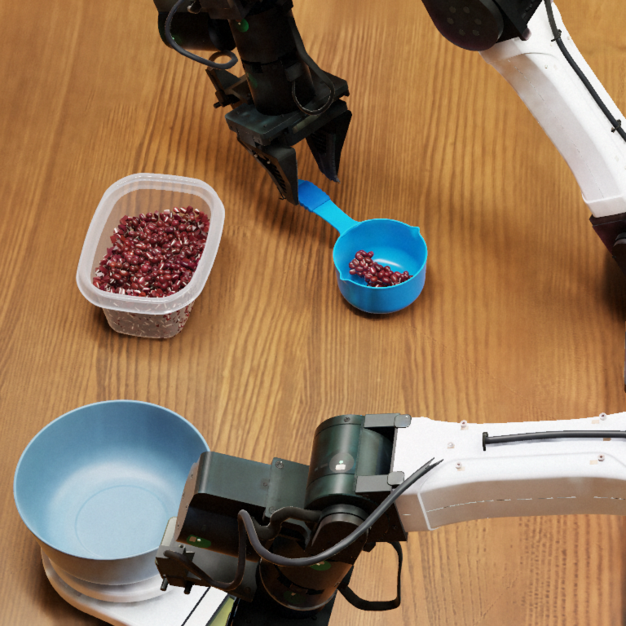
1. To grasp the clear plastic container @ 128,193, what opening width is needed?
It's about 0.12 meters across.
2. What's the distance from my viewpoint to the clear plastic container @ 128,193?
2.38 meters, roughly.
